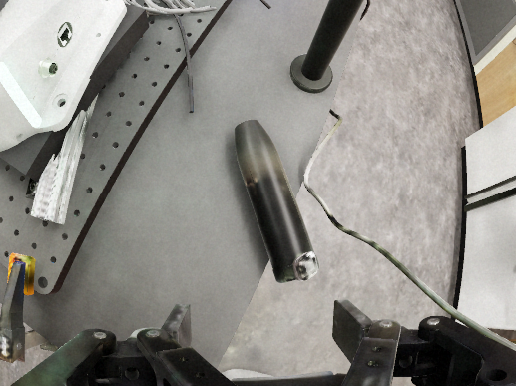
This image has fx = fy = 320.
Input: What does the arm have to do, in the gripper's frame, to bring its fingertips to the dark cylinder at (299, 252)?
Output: 4.0 centimeters right, then 1.6 centimeters up, then 9.9 centimeters forward
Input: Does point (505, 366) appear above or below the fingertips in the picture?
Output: Below
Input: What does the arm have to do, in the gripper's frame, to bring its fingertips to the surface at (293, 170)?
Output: 4.6 centimeters right, then 8.9 centimeters up, then 15.7 centimeters forward
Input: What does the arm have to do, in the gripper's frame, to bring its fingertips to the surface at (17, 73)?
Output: 17.8 centimeters left, then 15.1 centimeters up, then 3.1 centimeters forward
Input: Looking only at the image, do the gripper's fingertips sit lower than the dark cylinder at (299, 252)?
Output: Yes
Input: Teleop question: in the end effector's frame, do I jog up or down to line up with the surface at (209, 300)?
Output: Down
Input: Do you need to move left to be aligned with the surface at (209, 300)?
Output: Yes
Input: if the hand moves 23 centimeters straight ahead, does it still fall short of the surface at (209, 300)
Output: No
